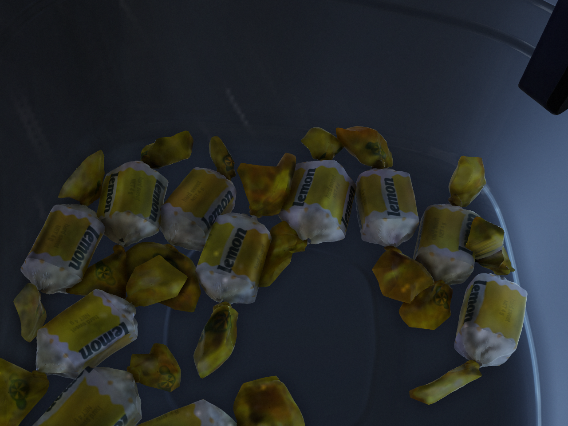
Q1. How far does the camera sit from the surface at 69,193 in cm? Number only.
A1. 18.0

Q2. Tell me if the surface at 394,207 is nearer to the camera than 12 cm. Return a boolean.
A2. false

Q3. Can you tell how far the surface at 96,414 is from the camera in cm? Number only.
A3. 15.2

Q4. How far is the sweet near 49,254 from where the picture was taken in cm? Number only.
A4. 17.1

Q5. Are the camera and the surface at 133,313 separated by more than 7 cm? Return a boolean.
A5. true

